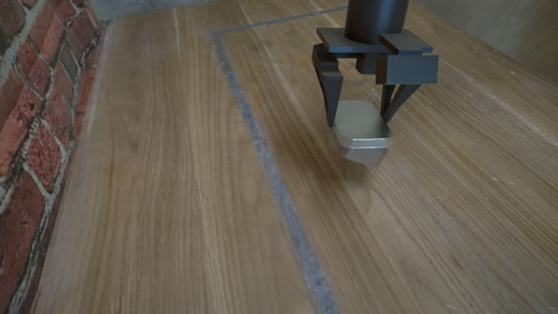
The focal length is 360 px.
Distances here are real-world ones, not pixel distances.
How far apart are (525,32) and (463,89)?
108.2 cm

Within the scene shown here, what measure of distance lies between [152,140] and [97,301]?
25.0 centimetres

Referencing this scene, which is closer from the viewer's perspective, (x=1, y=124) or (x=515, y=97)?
(x=1, y=124)

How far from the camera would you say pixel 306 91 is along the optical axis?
60.7 centimetres

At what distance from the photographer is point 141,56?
2.514 ft

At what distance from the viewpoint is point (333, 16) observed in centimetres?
84.2

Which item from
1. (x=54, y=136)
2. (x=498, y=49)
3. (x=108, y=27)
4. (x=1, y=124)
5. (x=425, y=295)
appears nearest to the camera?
(x=425, y=295)

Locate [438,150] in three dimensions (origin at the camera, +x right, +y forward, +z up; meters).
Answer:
(0.208, 0.473, 0.009)

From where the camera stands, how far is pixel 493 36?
1.339m

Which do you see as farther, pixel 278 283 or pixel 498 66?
pixel 498 66

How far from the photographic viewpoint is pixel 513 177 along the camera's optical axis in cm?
42.7

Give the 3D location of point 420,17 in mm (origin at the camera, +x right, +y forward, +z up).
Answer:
(310, 794, 305)

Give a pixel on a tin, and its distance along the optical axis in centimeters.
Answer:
(369, 148), 39.1 centimeters

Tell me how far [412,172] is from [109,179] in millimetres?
394

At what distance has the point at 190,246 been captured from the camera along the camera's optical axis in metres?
0.392

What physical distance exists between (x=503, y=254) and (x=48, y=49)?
0.686m

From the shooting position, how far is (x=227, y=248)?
386mm

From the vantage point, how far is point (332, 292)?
1.116 ft
